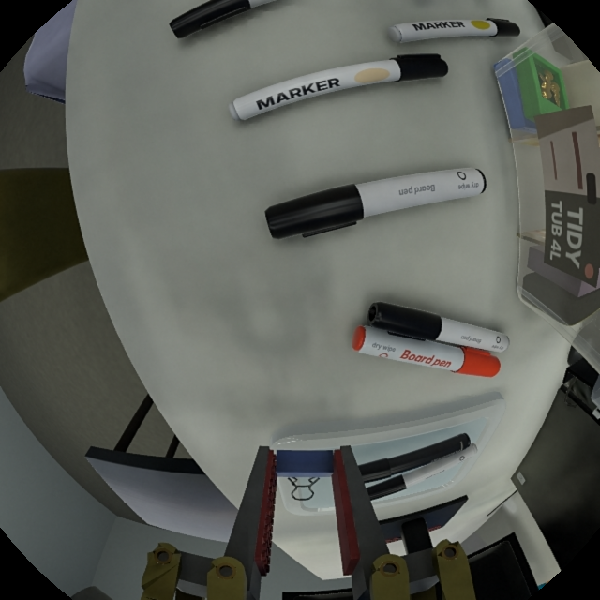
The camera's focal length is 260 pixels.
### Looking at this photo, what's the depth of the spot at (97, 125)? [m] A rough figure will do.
Approximately 0.11 m

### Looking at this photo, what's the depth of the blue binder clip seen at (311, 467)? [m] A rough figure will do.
Approximately 0.10 m

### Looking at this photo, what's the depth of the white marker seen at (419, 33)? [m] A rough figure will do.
Approximately 0.08 m

